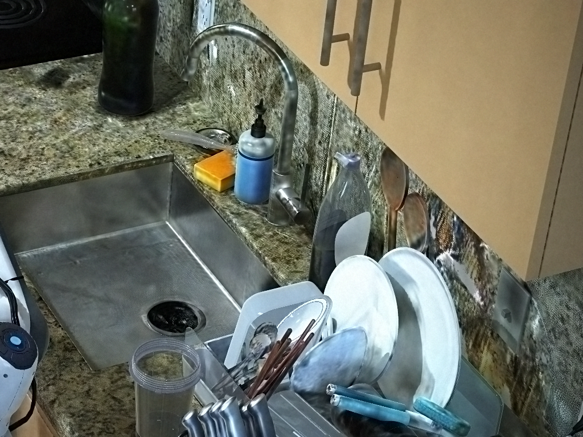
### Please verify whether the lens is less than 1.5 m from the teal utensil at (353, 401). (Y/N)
N

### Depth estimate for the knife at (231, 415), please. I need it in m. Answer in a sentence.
The knife at (231, 415) sits 2.40 m from the camera.

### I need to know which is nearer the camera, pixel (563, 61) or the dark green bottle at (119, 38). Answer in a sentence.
Comparing pixel (563, 61) and the dark green bottle at (119, 38), the smaller distance from the camera belongs to pixel (563, 61).

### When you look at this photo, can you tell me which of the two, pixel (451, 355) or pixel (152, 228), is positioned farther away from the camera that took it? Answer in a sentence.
Out of pixel (451, 355) and pixel (152, 228), the one further from the camera is pixel (152, 228).

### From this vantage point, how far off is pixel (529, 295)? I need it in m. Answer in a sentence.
The range from the camera to pixel (529, 295) is 2.74 m.

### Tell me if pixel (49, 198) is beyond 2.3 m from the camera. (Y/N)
Y

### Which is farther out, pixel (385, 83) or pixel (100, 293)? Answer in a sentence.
Between pixel (385, 83) and pixel (100, 293), the more distant from the lens is pixel (100, 293).

